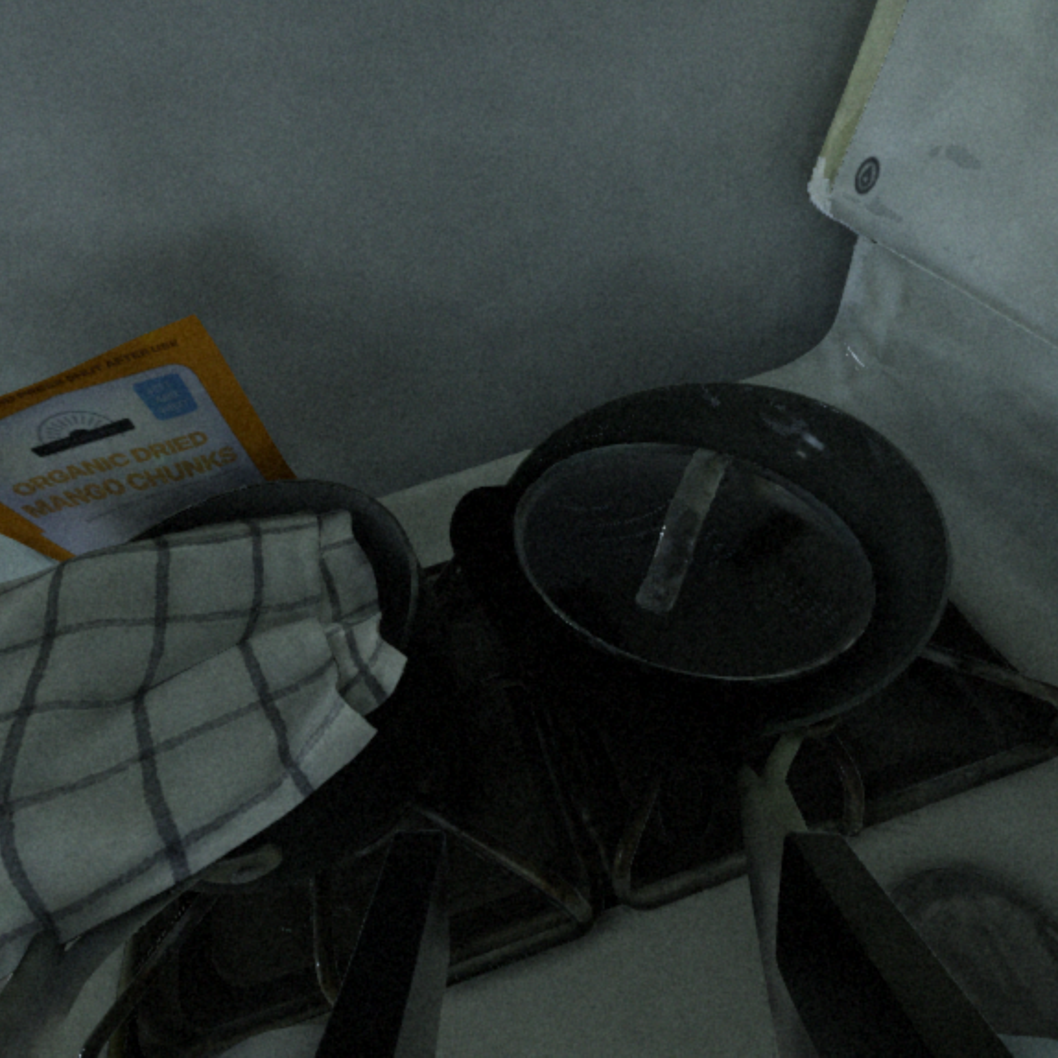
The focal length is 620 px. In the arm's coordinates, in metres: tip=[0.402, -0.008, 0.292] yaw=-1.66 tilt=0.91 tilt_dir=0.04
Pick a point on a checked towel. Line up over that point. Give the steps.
Checked towel: at (54, 725)
Going straight down, the gripper lands at: (652, 993)
Gap right in the picture ≈ -0.191 m
Gap up in the picture ≈ 0.067 m
Picture right, in the arm's axes = (cos(yaw), sin(yaw)) = (cos(-1.66), sin(-1.66)) = (-0.089, -0.996)
Picture up, in the arm's axes = (-sin(yaw), cos(yaw)) = (0.996, -0.089)
Move = gap right × picture right + gap up × picture up = -0.191 × (-0.089, -0.996) + 0.067 × (0.996, -0.089) = (0.084, 0.184) m
New position = tip + move = (0.402, -0.008) + (0.084, 0.184) = (0.486, 0.176) m
Length of the move = √(0.084² + 0.184²) = 0.202 m
Lined up already (within 0.02 m)? 0.202 ≥ 0.02, so no
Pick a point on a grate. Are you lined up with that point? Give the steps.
Grate: at (568, 896)
Going straight down, the gripper lands at: (652, 993)
Gap right in the picture ≈ -0.029 m
Gap up in the picture ≈ 0.029 m
Picture right, in the arm's axes = (cos(yaw), sin(yaw)) = (cos(-1.66), sin(-1.66)) = (-0.089, -0.996)
Picture up, in the arm's axes = (-sin(yaw), cos(yaw)) = (0.996, -0.089)
Move = gap right × picture right + gap up × picture up = -0.029 × (-0.089, -0.996) + 0.029 × (0.996, -0.089) = (0.031, 0.026) m
New position = tip + move = (0.402, -0.008) + (0.031, 0.026) = (0.433, 0.018) m
Length of the move = √(0.031² + 0.026²) = 0.040 m
Lined up (within 0.02 m)? 0.040 ≥ 0.02, so no
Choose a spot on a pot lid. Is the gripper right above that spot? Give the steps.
Pot lid: at (743, 552)
Going straight down, the gripper lands at: (652, 993)
Gap right in the picture ≈ 0.063 m
Gap up in the picture ≈ 0.154 m
Picture right, in the arm's axes = (cos(yaw), sin(yaw)) = (cos(-1.66), sin(-1.66)) = (-0.089, -0.996)
Picture up, in the arm's axes = (-sin(yaw), cos(yaw)) = (0.996, -0.089)
Move = gap right × picture right + gap up × picture up = 0.063 × (-0.089, -0.996) + 0.154 × (0.996, -0.089) = (0.148, -0.076) m
New position = tip + move = (0.402, -0.008) + (0.148, -0.076) = (0.550, -0.084) m
Length of the move = √(0.148² + (-0.076)²) = 0.166 m
Lined up (within 0.02 m)? 0.166 ≥ 0.02, so no
